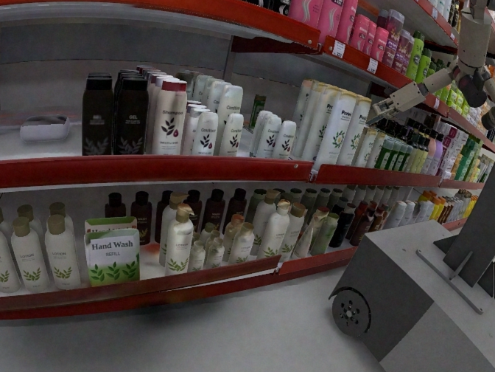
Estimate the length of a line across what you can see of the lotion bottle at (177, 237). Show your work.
Physical span: about 19.5 cm
Edges: (174, 274), (181, 192)
Span in the image = sqrt((181 - 174)^2 + (274 - 192)^2) = 82 px
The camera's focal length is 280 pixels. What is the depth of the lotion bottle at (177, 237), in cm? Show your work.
Depth = focal length * physical span / span in the image = 280 * 19.5 / 82 = 66.6 cm
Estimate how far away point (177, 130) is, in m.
0.49
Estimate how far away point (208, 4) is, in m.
0.44
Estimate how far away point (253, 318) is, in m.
0.75
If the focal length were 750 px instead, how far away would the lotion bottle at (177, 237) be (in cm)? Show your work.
Depth = focal length * physical span / span in the image = 750 * 19.5 / 82 = 178.4 cm
